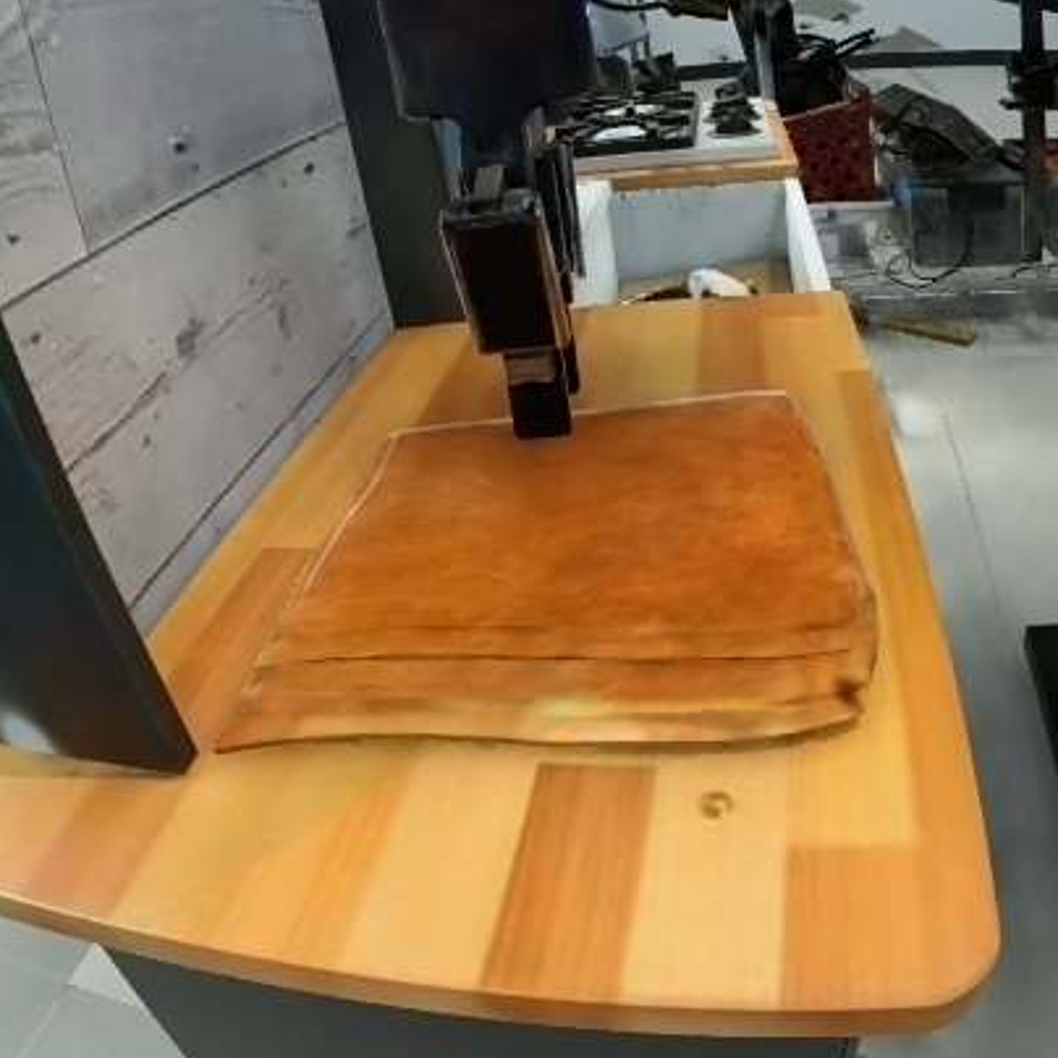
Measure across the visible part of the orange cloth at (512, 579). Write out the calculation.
Actual size ≈ 17.6 cm
Opposite edges: (290, 594), (861, 558)
Apparent size = √((861 - 290)² + (594 - 558)²) = 572 px
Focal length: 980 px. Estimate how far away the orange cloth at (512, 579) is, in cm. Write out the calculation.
Depth = focal length · actual size / apparent size = 980 · 17.6 / 572 = 30.2 cm
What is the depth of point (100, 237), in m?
0.30
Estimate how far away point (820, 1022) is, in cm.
15.7
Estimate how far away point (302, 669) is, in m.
0.28
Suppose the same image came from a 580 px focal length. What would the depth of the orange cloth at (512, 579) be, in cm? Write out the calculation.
Depth = focal length · actual size / apparent size = 580 · 17.6 / 572 = 17.8 cm
